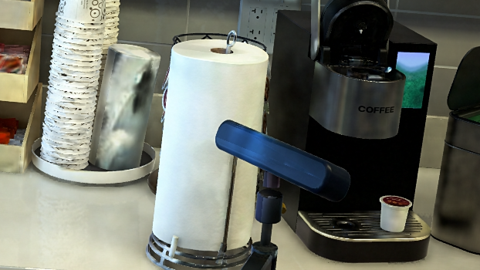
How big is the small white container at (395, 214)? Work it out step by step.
True span ≈ 5.9 cm
Edges: (395, 195), (395, 232)
Span in the image = 232 − 195 = 37 px
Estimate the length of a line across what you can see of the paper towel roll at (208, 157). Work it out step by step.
True span ≈ 31.1 cm
Edges: (199, 250), (221, 40)
Span in the image = √((221 − 199)² + (250 − 40)²) = 211 px
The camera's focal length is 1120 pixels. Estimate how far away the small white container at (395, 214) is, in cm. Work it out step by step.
Distance = focal length × true span ÷ span in the image = 1120 × 5.9 ÷ 37 = 178.6 cm
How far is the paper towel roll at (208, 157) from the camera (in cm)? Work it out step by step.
Distance = focal length × true span ÷ span in the image = 1120 × 31.1 ÷ 211 = 165.1 cm
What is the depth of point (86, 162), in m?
2.01
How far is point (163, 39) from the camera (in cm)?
215.6
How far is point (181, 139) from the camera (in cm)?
160.0
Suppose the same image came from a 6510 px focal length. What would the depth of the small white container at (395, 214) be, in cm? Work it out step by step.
Distance = focal length × true span ÷ span in the image = 6510 × 5.9 ÷ 37 = 1038.1 cm
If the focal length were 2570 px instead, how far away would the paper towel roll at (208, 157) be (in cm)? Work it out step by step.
Distance = focal length × true span ÷ span in the image = 2570 × 31.1 ÷ 211 = 378.8 cm
